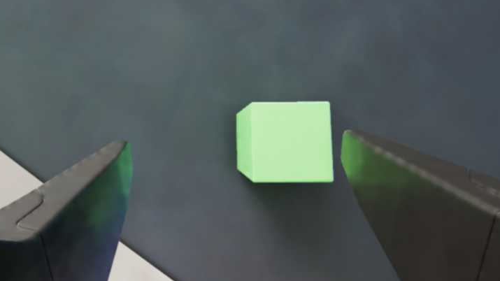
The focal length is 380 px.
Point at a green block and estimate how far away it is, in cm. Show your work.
Location: (304, 154)
Opposite edges: (284, 102), (285, 182)
Size in the image = √((285 − 284)² + (182 − 102)²) = 80 px
True size ≈ 2.8 cm
Distance = focal length × true size ÷ size in the image = 380 × 2.8 ÷ 80 = 13.3 cm
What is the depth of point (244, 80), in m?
0.197
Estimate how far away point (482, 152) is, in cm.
19.1
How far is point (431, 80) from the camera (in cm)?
19.5
